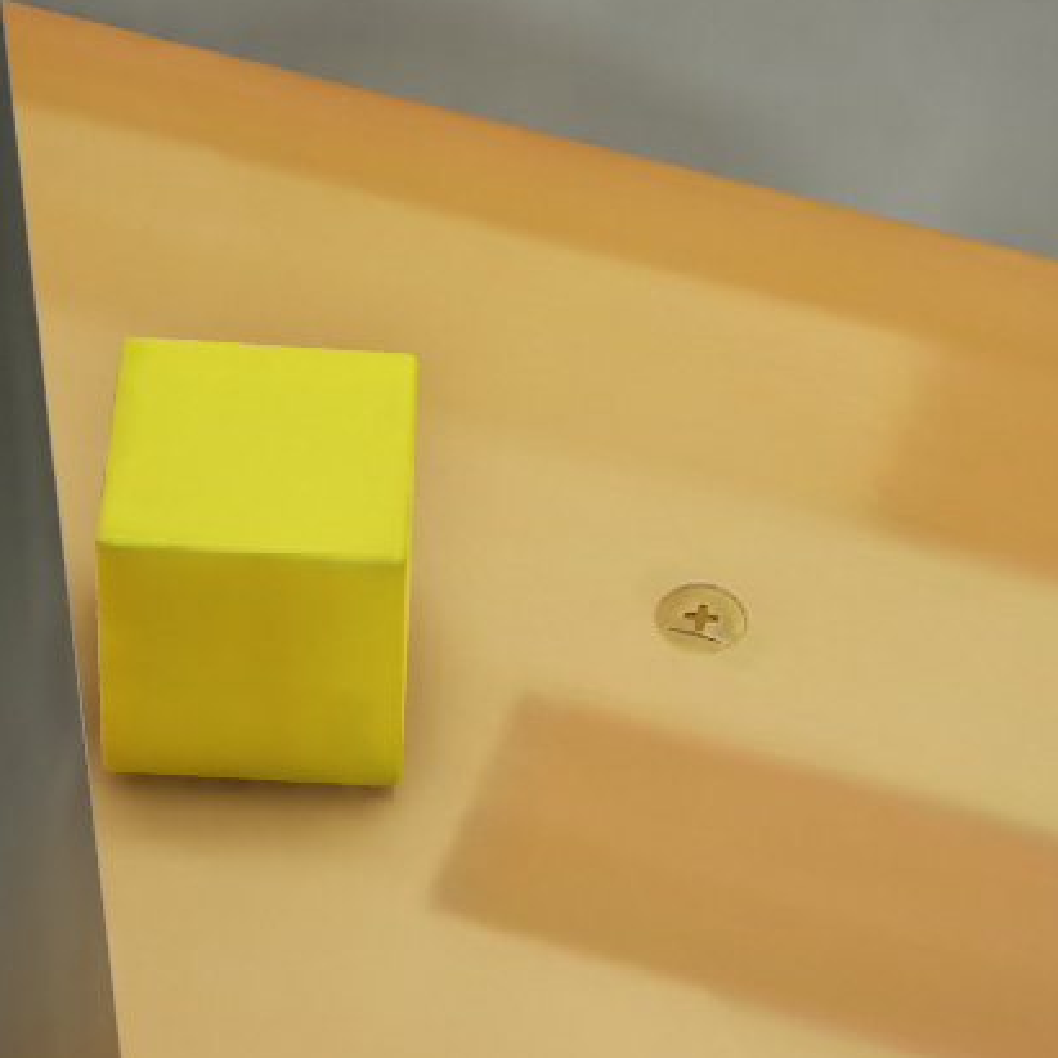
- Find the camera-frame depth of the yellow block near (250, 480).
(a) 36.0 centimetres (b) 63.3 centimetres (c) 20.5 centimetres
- (a)
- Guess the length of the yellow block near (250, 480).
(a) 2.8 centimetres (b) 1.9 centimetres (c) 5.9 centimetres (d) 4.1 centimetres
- (d)
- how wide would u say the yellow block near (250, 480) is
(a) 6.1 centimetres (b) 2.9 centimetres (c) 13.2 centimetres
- (b)
